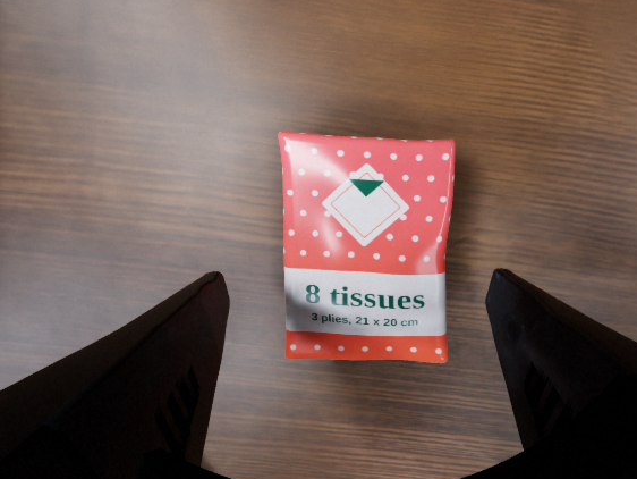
Distance of the point at x=207, y=68 from the lens in centimetres?

12 centimeters

How far from the tips of my gripper is the point at x=22, y=109 in centimetres?

14 centimeters

Going by the picture from the wrist, should the gripper shift up or shift down to point at the point at x=361, y=8?

up

Robot, how far forward along the tool axis is the point at x=361, y=8 from your fingertips in centimetres?

6 centimeters

You're looking through the wrist camera. How would you move to aim straight at the point at x=207, y=68 in centimetres?

left by 5 centimeters, then up by 6 centimeters

